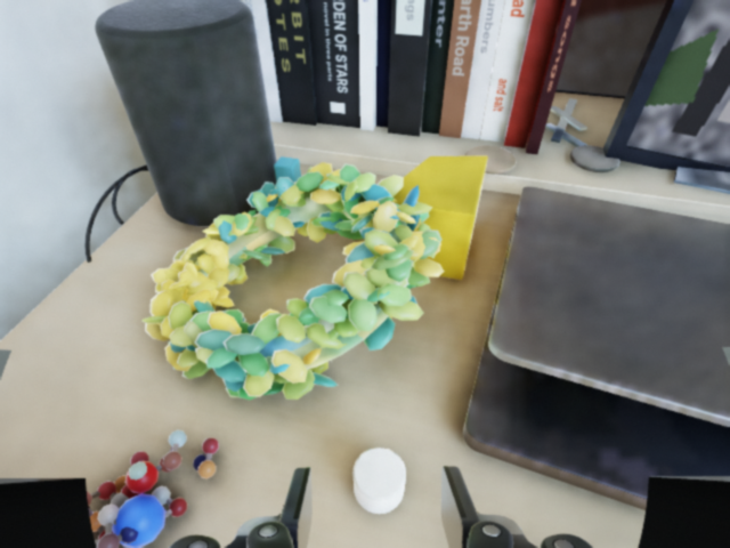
Q: How far away from the viewer does the molecule model at (128, 510) sit? In inches, please. Round it. Reply in plain English.
A: 8 in from the camera.
Q: How far away from the viewer does the book at (295, 15) sit? In inches, please. Round it. Reply in plain English.
A: 16 in from the camera.
Q: How far away from the viewer does the small white bottle cap at (383, 481) sit? In inches, please. Round it. Reply in plain English.
A: 9 in from the camera.
Q: How far away from the viewer does the surface at (146, 263) sit? In inches, please. Round it. Reply in plain English.
A: 14 in from the camera.
Q: How far away from the viewer does the yellow green ring at (330, 309) sit? In inches, please. Round it. Reply in plain English.
A: 9 in from the camera.
Q: How far away from the viewer does the surface at (335, 190) sit? In inches, please. Round it. Reply in plain English.
A: 12 in from the camera.
